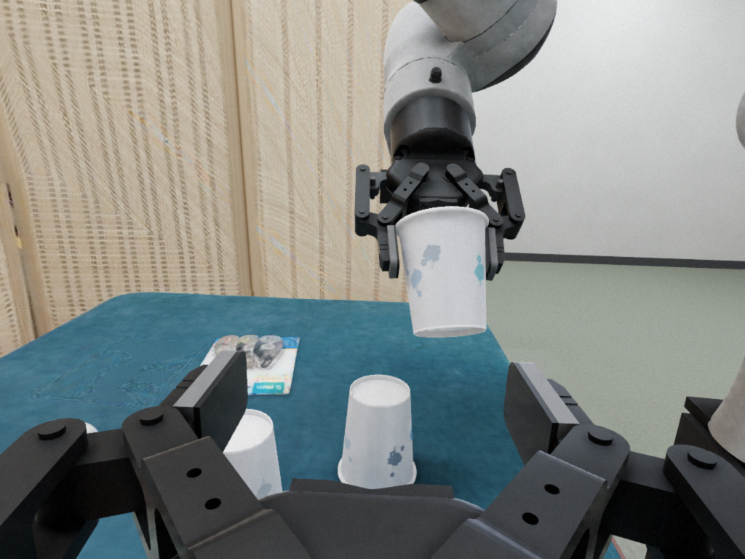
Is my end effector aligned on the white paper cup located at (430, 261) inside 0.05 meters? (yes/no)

Yes.

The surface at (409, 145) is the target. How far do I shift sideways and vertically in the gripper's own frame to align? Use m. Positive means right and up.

(0.024, 0.083)

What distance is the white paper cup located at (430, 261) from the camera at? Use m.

0.317

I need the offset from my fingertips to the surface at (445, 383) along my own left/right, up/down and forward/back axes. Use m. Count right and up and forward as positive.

(0.084, -0.208, 0.389)

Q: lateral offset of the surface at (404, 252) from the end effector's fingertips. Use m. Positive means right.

0.018

